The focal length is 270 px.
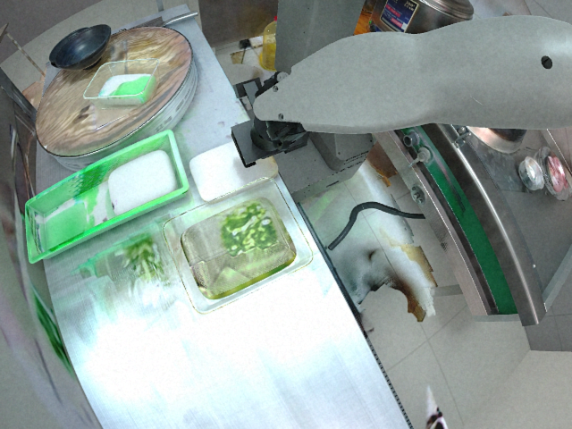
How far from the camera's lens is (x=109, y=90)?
1.528ft

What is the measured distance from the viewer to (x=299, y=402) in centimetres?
42.4

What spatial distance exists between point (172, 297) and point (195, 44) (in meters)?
0.716

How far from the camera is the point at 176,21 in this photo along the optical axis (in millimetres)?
705

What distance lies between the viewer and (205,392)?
0.413 m

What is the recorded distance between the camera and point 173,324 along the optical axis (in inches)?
17.64

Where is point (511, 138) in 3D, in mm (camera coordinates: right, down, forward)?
(809, -274, 697)

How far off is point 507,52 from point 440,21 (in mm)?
1041

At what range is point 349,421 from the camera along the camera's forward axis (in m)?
0.416

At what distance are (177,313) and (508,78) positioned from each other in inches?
22.36

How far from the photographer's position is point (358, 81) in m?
0.204

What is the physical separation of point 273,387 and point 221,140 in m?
0.524

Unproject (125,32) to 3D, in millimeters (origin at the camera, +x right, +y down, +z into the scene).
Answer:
(-490, -555, 585)

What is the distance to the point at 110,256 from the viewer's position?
47.2 centimetres

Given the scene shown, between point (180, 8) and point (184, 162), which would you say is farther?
point (180, 8)

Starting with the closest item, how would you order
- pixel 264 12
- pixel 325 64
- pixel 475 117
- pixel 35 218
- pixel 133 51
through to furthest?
pixel 475 117 → pixel 325 64 → pixel 35 218 → pixel 133 51 → pixel 264 12

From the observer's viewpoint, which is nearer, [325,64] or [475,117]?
[475,117]

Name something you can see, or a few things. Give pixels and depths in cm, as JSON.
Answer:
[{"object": "black hose", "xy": [422, 216], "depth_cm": 134.5}, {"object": "clear plastic tub", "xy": [113, 103], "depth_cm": 46.2}, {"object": "green plastic tray", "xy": [73, 214], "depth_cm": 48.4}, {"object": "black bowl", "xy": [71, 54], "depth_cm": 49.8}]
